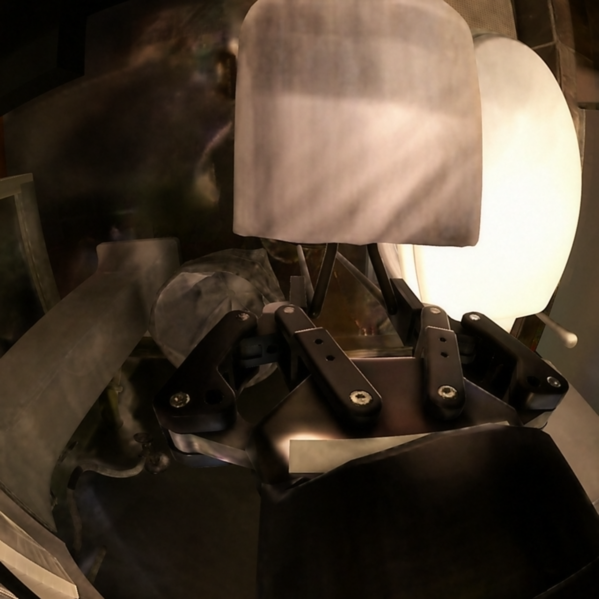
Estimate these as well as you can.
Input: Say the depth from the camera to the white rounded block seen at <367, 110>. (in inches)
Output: 3
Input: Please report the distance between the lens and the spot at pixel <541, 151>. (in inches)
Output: 12
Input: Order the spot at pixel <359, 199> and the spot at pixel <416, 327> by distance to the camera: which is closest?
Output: spot at pixel <359, 199>
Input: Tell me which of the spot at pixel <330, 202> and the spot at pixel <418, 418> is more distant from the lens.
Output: spot at pixel <330, 202>
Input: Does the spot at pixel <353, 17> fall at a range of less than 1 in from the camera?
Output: nope
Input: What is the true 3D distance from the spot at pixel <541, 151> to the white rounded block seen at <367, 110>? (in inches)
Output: 16
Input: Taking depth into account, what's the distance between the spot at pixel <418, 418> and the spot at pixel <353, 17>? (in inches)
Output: 5
